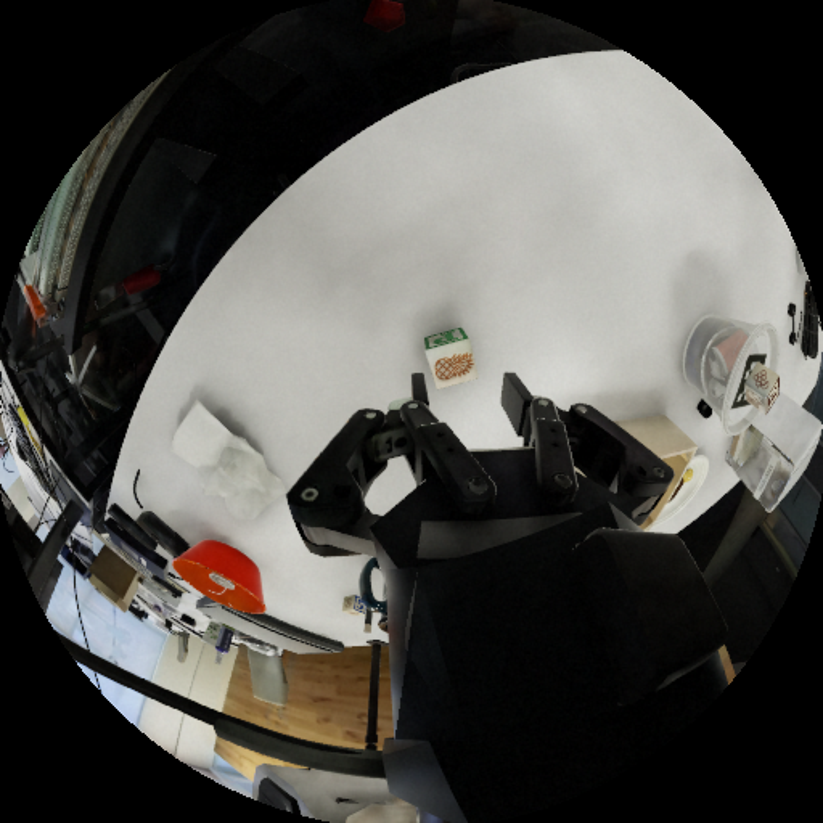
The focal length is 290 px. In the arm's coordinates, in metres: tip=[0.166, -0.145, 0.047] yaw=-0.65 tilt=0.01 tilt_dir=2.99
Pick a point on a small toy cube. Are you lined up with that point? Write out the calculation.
Small toy cube: at (449, 351)
Spot straight below the gripper: (458, 373)
Error right in the picture ≈ -0.007 m
Error up in the picture ≈ 0.016 m
Picture right, in the arm's axes = (cos(yaw), sin(yaw)) = (cos(-0.65), sin(-0.65)) = (0.796, -0.605)
Picture up, in the arm's axes = (-sin(yaw), cos(yaw)) = (0.605, 0.796)
Move = error right × picture right + error up × picture up = -0.007 × (0.796, -0.605) + 0.016 × (0.605, 0.796) = (0.004, 0.017) m
New position = tip + move = (0.166, -0.145) + (0.004, 0.017) = (0.170, -0.128) m
Distance to move = √(0.004² + 0.017²) = 0.017 m
Lined up (within 0.02 m)? 0.017 < 0.02, so yes
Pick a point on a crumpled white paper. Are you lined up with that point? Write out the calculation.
Crumpled white paper: at (208, 441)
Spot straight below the gripper: (458, 373)
Error right in the picture ≈ -0.238 m
Error up in the picture ≈ -0.068 m
Picture right, in the arm's axes = (cos(yaw), sin(yaw)) = (cos(-0.65), sin(-0.65)) = (0.796, -0.605)
Picture up, in the arm's axes = (-sin(yaw), cos(yaw)) = (0.605, 0.796)
Move = error right × picture right + error up × picture up = -0.238 × (0.796, -0.605) + (-0.068) × (0.605, 0.796) = (-0.231, 0.090) m
New position = tip + move = (0.166, -0.145) + (-0.231, 0.090) = (-0.065, -0.055) m
Distance to move = √((-0.231)² + 0.090²) = 0.248 m
Lined up (within 0.02 m)? 0.248 ≥ 0.02, so no
